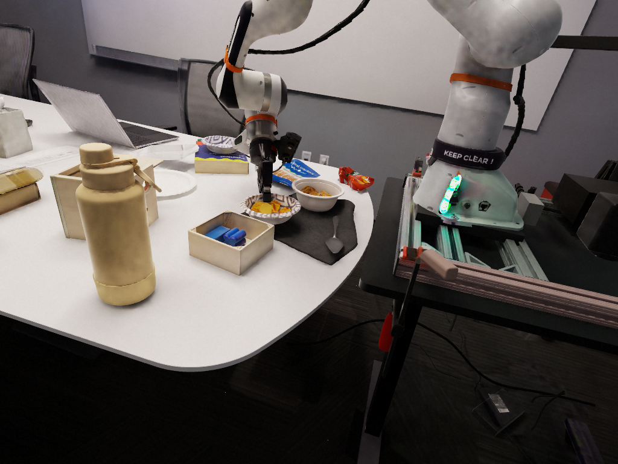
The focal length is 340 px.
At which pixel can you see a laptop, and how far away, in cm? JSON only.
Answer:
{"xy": [75, 112], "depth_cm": 126.9}

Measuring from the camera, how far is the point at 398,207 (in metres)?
0.838

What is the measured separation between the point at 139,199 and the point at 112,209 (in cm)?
4.1

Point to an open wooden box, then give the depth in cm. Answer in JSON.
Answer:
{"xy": [260, 243], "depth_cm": 72.0}

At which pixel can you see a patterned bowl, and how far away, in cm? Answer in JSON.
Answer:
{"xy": [282, 199], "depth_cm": 91.3}

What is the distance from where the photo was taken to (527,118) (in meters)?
2.017

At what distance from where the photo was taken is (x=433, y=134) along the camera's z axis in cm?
222.8

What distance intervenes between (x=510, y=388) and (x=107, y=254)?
1587 millimetres

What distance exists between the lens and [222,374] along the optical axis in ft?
4.351

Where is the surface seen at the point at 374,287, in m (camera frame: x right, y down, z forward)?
(0.104, 0.088, 0.538)

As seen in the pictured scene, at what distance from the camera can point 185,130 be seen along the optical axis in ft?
7.383

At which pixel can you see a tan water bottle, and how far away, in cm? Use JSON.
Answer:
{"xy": [107, 237], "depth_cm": 50.4}

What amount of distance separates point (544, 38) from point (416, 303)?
43.0 centimetres

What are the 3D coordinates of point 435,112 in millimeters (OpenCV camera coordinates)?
(805, -759, 2152)

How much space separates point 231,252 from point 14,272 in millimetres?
386

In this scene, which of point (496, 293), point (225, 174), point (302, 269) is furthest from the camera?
point (225, 174)

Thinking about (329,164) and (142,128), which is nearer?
(142,128)

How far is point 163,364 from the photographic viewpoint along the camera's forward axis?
0.482 m

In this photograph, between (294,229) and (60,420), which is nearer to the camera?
(294,229)

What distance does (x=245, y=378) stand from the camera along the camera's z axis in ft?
4.336

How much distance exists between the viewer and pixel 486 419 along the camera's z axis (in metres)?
1.248
